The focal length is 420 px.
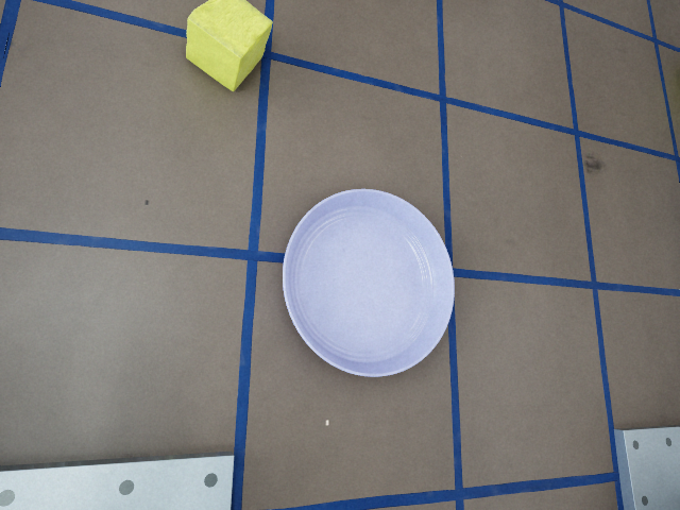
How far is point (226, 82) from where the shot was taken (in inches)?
17.70

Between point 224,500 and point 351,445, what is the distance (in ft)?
0.428

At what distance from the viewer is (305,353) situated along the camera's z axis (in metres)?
0.431

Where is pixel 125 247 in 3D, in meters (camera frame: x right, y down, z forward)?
(-0.199, -0.007, 0.391)

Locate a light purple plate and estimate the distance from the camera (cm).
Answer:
(354, 315), 45.4 cm

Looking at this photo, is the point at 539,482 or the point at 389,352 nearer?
the point at 389,352

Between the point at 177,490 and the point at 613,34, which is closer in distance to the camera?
the point at 177,490

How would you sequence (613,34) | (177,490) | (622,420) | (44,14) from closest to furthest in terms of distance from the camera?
(177,490) → (44,14) → (622,420) → (613,34)

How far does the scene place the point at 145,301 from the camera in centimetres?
38.8

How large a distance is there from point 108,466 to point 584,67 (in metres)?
0.840

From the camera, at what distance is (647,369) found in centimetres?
60.3

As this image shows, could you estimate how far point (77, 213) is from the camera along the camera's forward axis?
1.255 ft

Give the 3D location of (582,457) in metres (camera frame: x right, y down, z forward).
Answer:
(0.306, 0.255, 0.530)

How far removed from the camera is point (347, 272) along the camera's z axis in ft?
1.509

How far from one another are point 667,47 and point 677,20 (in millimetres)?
89

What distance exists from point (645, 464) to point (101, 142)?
0.744m

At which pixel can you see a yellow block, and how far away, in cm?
[215,24], 40.4 cm

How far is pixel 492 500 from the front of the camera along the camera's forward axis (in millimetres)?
473

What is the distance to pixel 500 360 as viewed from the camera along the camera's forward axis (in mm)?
516
